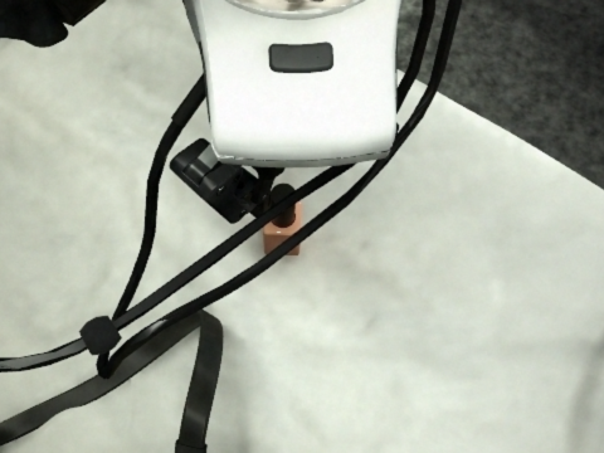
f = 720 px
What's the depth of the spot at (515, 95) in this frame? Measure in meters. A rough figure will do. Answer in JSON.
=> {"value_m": 1.58}
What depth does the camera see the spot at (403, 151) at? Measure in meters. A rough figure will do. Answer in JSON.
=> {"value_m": 0.58}
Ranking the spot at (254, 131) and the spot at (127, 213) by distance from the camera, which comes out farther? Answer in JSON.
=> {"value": "spot at (127, 213)"}
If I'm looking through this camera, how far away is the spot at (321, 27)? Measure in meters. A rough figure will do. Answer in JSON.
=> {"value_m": 0.24}
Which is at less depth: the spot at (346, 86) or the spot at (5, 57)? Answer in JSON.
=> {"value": "spot at (346, 86)"}
